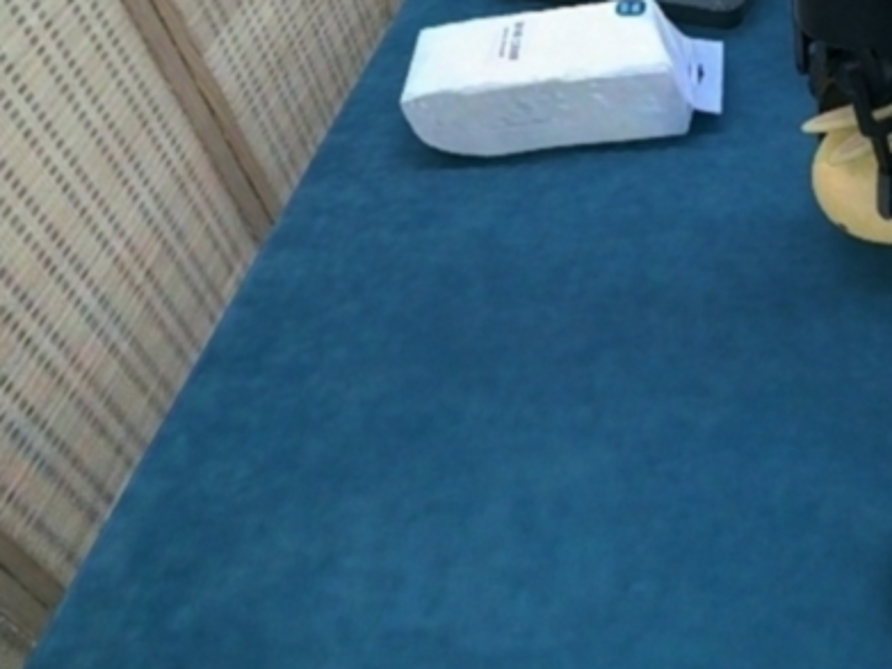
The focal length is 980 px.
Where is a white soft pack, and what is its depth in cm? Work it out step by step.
Position in the image: (578, 78)
Edge pixels: (401, 95), (723, 58)
Size in pixels = √((723 − 401)² + (95 − 58)²) = 324 px
Real size ≈ 27.0 cm
Depth = focal length × real size / size in pixels = 980 × 27.0 / 324 = 81.7 cm
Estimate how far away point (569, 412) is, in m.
0.61
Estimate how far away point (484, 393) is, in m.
0.63
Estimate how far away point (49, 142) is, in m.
0.96
